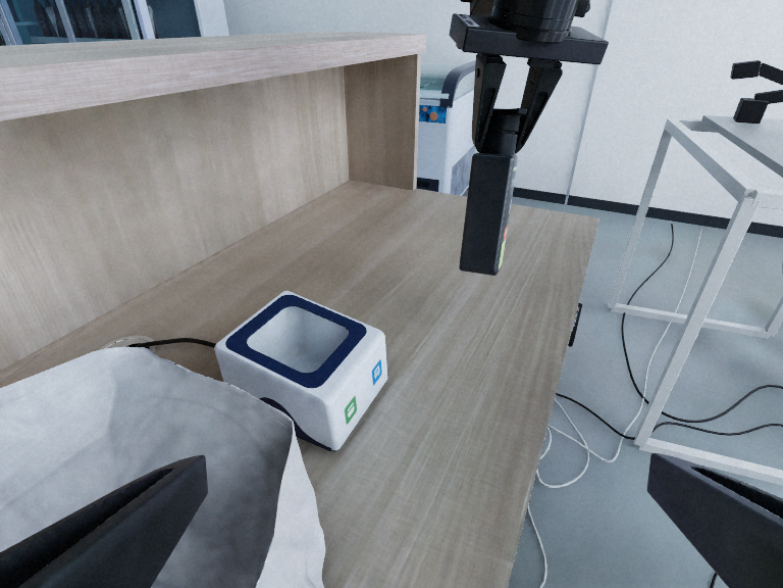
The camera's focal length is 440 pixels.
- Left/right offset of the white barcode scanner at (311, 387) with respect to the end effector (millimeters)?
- Left by 67 millimeters
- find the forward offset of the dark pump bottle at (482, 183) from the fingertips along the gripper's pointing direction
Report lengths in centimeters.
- 27.6 centimeters
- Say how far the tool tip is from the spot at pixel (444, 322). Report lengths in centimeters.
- 39.7 centimeters
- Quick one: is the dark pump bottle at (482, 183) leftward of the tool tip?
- No
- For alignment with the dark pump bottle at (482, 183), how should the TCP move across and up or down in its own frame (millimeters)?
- Right by 67 millimeters / up by 102 millimeters
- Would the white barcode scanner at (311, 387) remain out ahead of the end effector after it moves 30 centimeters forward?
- No
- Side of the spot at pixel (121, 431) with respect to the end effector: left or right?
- Left
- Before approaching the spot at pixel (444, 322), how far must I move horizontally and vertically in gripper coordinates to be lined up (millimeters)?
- Right by 50 millimeters / down by 34 millimeters
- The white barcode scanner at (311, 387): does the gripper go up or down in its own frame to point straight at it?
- Down
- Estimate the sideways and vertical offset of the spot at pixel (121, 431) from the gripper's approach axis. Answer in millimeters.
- Left by 206 millimeters / down by 84 millimeters
